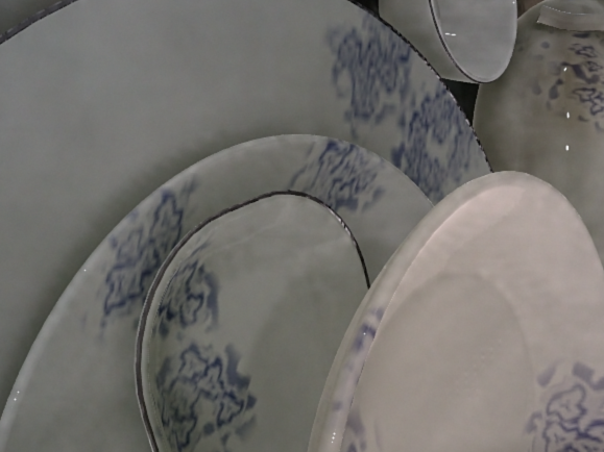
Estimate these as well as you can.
I'd like the distance from the camera to the point at column 62, row 321. (in inches)
Answer:
The depth is 5 in.
What's the distance to the point at column 160, row 404 from the camera position? (in inches)
Answer:
It's about 6 in away.
Which sits closer to the camera, the point at column 62, row 434 or the point at column 216, row 360, in this frame?
Answer:
Going with the point at column 62, row 434.
I'm wondering how far the point at column 62, row 434 is from the point at column 264, row 157. (in inches)
Answer:
I get 3 in.
What's the camera depth reading for the point at column 579, row 344? (in inches)
Answer:
The depth is 6 in.
